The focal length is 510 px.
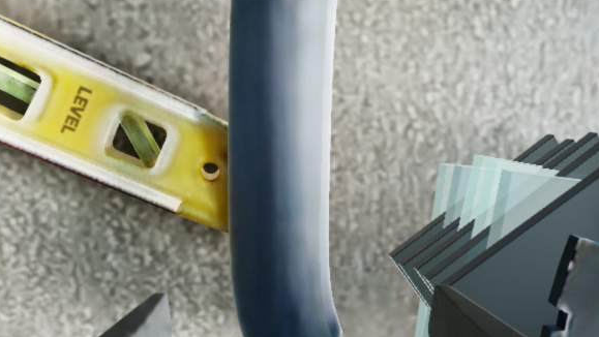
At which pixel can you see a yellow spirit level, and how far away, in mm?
[180,183], 207 mm

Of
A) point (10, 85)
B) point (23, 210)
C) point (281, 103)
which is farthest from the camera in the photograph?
point (23, 210)

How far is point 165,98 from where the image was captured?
0.201 meters

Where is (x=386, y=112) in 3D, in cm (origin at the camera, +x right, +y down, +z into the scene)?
(3.9, -2.6, 23.3)

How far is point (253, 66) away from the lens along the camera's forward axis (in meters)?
0.172

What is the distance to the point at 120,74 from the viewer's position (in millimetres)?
197

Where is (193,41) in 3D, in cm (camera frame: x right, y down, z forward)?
(-4.5, -5.4, 21.5)

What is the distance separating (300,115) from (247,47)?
29 millimetres

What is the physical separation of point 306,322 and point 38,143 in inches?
4.85

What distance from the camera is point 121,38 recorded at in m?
0.210

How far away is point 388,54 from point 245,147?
89 millimetres

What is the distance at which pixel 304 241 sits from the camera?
182 millimetres

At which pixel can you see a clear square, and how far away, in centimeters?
(536, 190), 18.8 centimeters

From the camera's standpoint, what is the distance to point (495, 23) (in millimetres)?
234

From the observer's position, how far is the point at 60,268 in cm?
22.1

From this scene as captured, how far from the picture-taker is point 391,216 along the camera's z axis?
241 mm

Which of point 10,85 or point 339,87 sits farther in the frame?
point 339,87

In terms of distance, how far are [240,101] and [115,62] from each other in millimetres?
69

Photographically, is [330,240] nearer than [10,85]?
No
